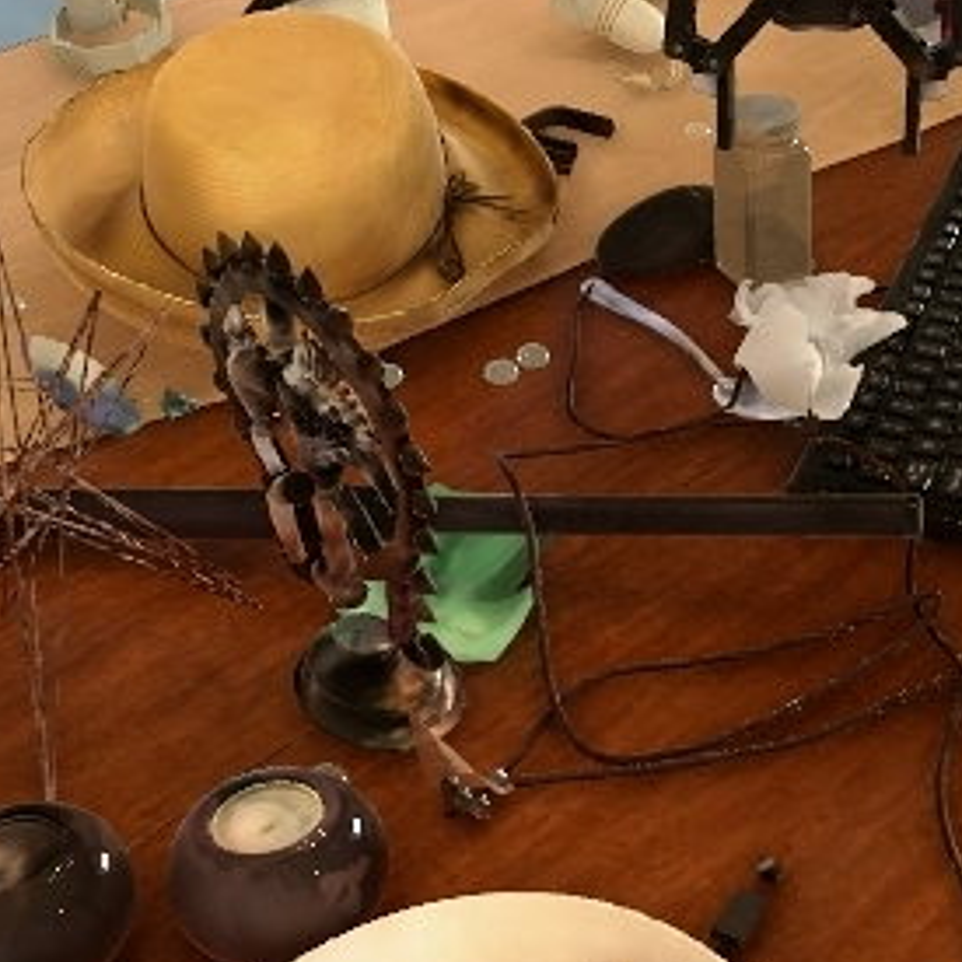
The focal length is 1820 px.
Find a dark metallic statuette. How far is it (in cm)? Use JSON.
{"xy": [390, 655], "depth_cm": 75.8}
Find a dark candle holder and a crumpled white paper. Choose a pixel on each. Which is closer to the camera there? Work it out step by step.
Dark candle holder: at (274, 890), depth: about 62.5 cm
Crumpled white paper: at (785, 330), depth: about 91.1 cm
Compare the depths: 62.5 < 91.1
Answer: dark candle holder
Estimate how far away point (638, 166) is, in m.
1.198
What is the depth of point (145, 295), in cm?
95.4
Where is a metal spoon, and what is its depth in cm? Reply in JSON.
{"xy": [746, 407], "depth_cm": 95.5}
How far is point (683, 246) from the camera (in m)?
1.075
